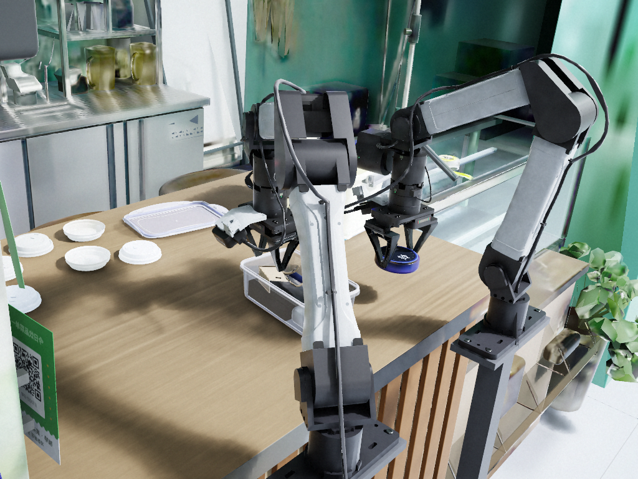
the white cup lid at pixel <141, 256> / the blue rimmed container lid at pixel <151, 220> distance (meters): 0.2
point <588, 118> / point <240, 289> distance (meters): 0.7
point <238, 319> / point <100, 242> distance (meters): 0.4
